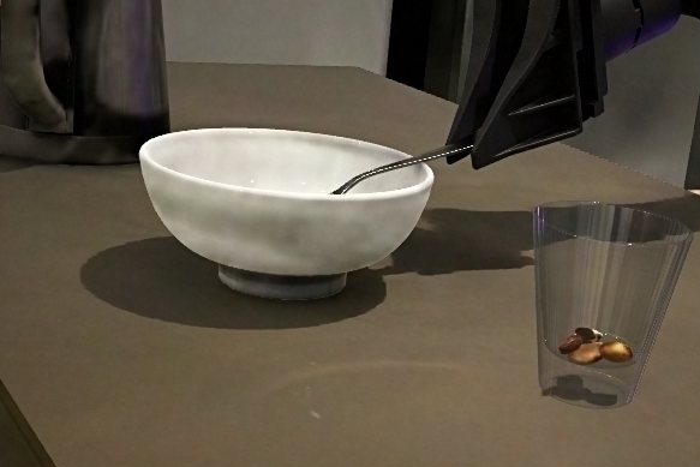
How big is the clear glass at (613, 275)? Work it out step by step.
Physical size ≈ 10.3 cm
Edge pixels: (613, 203), (613, 407)
Size in the image = 407 - 203 = 204 px
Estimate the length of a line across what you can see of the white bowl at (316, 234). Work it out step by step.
Physical size ≈ 14.1 cm
Edge pixels: (151, 202), (415, 226)
Size in the image = √((415 - 151)² + (226 - 202)²) = 265 px
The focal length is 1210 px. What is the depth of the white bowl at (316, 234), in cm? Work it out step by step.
Depth = focal length · physical size / size in the image = 1210 · 14.1 / 265 = 64.4 cm
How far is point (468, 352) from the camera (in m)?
0.626
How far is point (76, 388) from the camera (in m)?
0.529
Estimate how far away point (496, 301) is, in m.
0.710
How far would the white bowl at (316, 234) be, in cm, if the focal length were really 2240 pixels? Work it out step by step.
Depth = focal length · physical size / size in the image = 2240 · 14.1 / 265 = 119.2 cm
